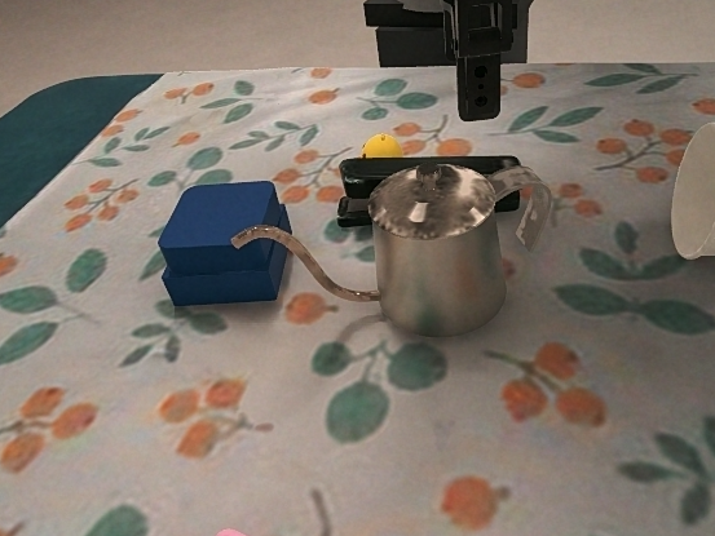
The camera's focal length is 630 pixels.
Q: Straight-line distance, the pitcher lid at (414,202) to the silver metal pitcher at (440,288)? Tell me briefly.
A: Around 46 mm, point to point.
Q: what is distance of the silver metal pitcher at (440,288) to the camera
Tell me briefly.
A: Estimated at 323 mm.
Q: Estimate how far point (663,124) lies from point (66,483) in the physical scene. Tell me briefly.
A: My estimate is 460 mm.
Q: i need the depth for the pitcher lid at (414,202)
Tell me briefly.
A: Maybe 315 mm.
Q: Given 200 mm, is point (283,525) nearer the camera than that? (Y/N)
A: N
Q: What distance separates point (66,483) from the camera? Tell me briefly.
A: Roughly 311 mm.
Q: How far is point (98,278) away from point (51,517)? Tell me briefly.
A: Somewhere around 177 mm.
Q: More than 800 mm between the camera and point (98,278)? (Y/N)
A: N
